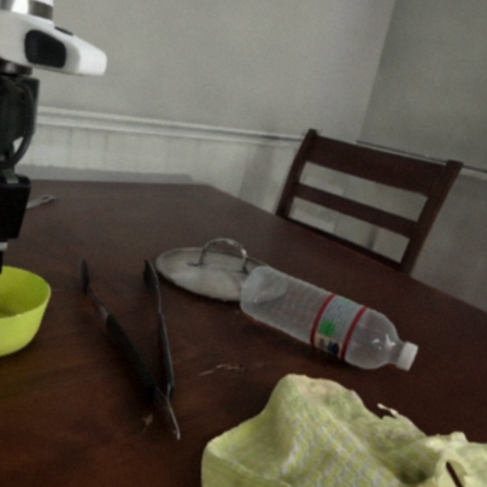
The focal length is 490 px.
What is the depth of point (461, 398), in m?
0.505
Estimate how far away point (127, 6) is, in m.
1.093
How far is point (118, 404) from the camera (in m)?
0.409
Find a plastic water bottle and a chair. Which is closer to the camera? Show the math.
Plastic water bottle: pixel (330, 334), depth ≈ 51.9 cm
Chair: pixel (408, 179), depth ≈ 111.3 cm
Comparison: 51.9 < 111.3
Answer: plastic water bottle
